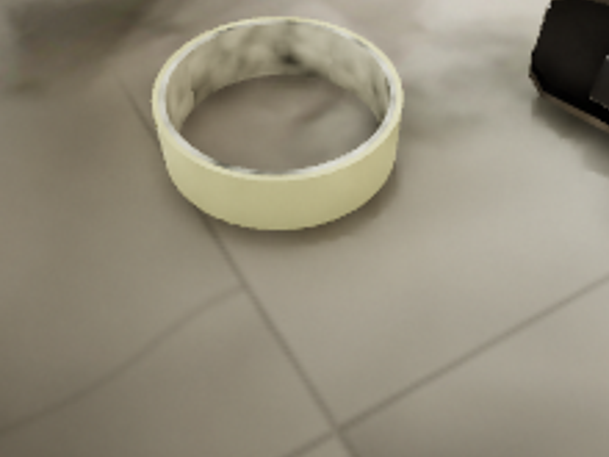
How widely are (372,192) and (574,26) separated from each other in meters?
0.09

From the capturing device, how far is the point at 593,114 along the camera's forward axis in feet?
0.79

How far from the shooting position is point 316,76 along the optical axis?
0.869 ft

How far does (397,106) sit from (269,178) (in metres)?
0.05

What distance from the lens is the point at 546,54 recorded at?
0.792 feet

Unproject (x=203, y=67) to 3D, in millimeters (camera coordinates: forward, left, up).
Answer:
(249, 37, 59)

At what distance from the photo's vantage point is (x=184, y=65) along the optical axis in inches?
9.41

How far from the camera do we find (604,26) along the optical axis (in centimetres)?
22.2

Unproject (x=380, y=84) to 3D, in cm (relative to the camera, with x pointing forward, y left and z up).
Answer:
(23.9, -2.7, 5.1)

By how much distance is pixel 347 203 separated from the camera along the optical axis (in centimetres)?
21.7

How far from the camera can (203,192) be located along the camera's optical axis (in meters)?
0.21

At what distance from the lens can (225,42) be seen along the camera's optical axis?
0.25m

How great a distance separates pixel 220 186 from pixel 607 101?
131mm

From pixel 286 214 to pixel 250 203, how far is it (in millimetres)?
12
